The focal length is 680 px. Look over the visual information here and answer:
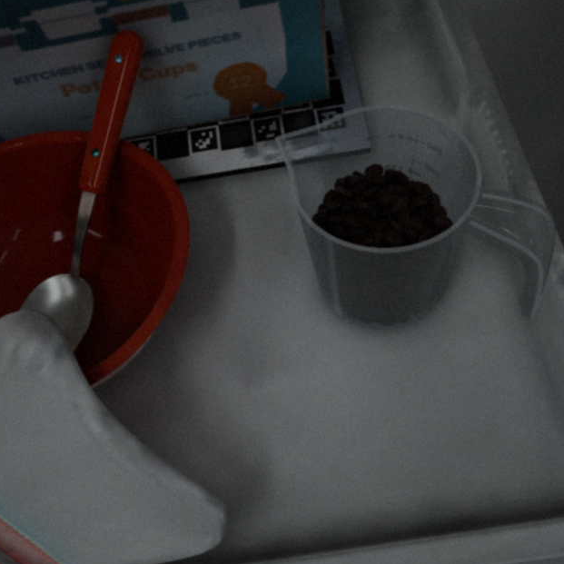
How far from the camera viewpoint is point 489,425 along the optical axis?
0.32 metres

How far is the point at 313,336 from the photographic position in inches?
14.02

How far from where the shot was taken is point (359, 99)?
425mm

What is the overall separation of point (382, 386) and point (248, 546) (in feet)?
0.32

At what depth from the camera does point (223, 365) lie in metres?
0.35

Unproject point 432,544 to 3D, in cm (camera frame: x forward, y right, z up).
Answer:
(26.9, 5.9, -10.3)

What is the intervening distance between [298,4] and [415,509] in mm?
260

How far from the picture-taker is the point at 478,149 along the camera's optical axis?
398 millimetres

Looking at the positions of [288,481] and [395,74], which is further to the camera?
[395,74]

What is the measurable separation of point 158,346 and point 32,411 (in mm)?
95

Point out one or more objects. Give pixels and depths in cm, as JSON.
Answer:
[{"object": "red handled spoon", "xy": [113, 103], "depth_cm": 35.1}, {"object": "clear measuring cup", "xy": [440, 148], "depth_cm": 32.2}]

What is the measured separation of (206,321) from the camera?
0.37 metres

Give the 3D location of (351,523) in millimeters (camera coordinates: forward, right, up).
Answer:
(306, 31, -108)

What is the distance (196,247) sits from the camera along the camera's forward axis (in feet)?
1.29

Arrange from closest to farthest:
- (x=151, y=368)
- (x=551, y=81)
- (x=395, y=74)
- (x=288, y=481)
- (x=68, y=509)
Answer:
1. (x=68, y=509)
2. (x=288, y=481)
3. (x=151, y=368)
4. (x=395, y=74)
5. (x=551, y=81)

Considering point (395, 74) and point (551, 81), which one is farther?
point (551, 81)

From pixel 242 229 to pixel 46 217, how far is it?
114mm

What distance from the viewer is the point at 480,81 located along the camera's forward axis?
398 mm
